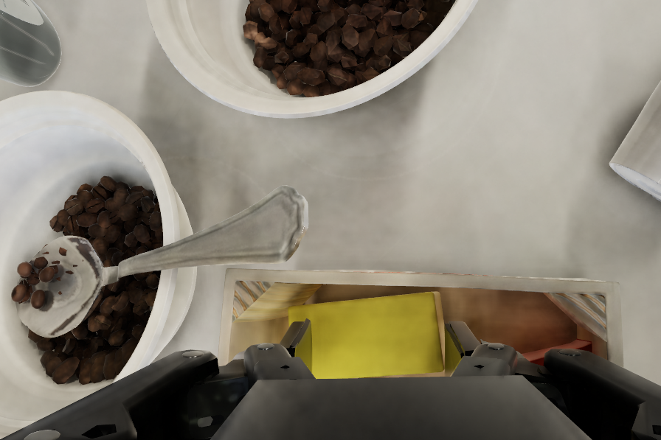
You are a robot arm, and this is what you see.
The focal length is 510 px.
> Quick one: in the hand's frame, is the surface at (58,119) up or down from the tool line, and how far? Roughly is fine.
up by 9 cm
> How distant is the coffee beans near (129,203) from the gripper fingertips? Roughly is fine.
15 cm
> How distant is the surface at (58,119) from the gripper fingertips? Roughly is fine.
18 cm
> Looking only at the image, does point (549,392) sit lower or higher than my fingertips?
lower
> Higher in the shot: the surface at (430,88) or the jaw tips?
the surface at (430,88)
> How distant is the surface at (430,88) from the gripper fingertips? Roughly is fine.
12 cm
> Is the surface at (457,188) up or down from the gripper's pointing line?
up
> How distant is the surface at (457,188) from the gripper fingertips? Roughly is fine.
8 cm
